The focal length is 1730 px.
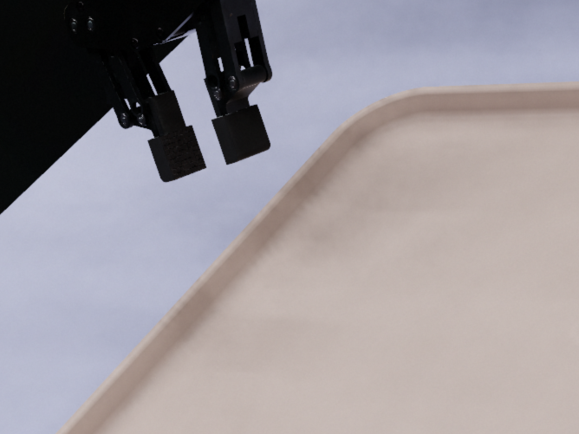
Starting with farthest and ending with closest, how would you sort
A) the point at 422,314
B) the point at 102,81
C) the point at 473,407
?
the point at 102,81, the point at 422,314, the point at 473,407

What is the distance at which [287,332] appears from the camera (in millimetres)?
664

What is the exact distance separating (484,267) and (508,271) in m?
0.012

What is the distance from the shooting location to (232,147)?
643 millimetres

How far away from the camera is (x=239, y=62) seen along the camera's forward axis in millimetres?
650

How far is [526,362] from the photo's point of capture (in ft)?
1.908

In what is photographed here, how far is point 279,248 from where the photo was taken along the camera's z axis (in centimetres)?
72.0

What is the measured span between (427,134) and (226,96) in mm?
132

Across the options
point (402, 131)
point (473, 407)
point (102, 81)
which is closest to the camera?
point (473, 407)

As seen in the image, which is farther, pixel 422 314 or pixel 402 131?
pixel 402 131

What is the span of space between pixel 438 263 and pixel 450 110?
4.34 inches

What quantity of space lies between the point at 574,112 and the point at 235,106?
5.73 inches

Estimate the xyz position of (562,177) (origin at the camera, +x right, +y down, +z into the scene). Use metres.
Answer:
(0.106, -0.015, 0.668)

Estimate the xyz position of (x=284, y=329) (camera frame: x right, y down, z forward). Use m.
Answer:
(-0.002, 0.043, 0.666)

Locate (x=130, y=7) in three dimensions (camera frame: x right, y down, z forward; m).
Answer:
(-0.060, -0.080, 0.655)

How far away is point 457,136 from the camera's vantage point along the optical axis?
73.1 centimetres

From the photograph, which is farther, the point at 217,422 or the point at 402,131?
the point at 402,131

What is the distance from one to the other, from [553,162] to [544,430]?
0.160 m

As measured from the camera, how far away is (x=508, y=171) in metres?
0.689

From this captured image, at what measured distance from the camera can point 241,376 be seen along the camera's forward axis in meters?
0.653

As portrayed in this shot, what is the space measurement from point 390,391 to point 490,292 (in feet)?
0.181

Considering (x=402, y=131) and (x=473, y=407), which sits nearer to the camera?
(x=473, y=407)

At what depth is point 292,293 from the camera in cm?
68.6
